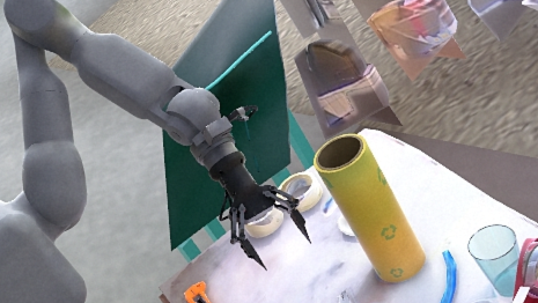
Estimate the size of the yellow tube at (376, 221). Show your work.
True span ~ 28.1 cm
Opposite edges: (332, 138), (407, 279)
Span in pixels = sqrt((407 - 332)**2 + (279 - 138)**2) = 160 px
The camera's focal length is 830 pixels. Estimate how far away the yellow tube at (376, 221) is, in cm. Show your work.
Depth = focal length * true span / span in pixels = 830 * 28.1 / 160 = 145.8 cm
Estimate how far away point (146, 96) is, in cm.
143.7
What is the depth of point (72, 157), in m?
1.42
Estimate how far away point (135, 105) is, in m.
1.45
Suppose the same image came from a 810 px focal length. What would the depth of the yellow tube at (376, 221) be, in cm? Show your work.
Depth = focal length * true span / span in pixels = 810 * 28.1 / 160 = 142.3 cm
